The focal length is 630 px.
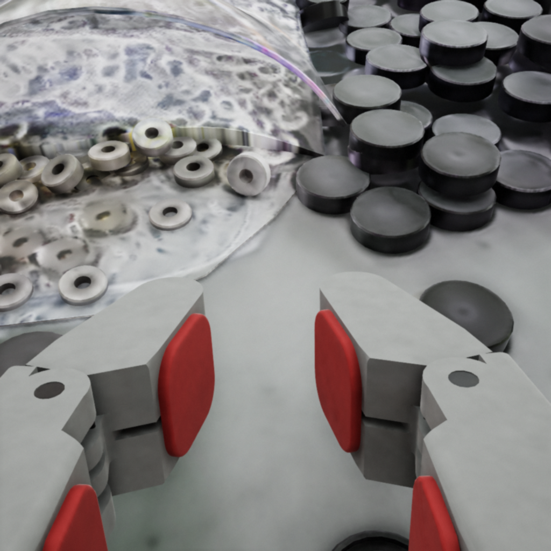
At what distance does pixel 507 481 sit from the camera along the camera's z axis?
0.099m

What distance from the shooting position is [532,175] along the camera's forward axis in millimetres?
278

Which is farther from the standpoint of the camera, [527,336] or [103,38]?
[103,38]

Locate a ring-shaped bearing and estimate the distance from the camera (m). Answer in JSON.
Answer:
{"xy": [157, 223], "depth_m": 0.272}

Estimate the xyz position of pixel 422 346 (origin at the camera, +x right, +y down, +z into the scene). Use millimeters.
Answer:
(33, 16, 139)

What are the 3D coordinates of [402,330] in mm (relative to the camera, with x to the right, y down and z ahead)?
(30, 13, 146)

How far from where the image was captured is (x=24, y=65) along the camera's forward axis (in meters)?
0.319

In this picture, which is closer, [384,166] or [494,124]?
[384,166]

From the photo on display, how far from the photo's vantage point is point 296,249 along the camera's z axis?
0.865 feet

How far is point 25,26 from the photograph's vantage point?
0.338 meters

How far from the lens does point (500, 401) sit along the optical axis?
0.387 ft

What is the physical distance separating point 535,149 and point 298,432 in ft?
0.637

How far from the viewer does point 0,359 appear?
0.213 m

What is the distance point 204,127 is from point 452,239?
131 millimetres

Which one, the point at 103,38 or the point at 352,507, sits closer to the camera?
the point at 352,507

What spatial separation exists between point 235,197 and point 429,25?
146 millimetres

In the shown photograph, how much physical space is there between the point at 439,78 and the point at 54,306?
21.5 centimetres

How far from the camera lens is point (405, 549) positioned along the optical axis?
0.561 ft
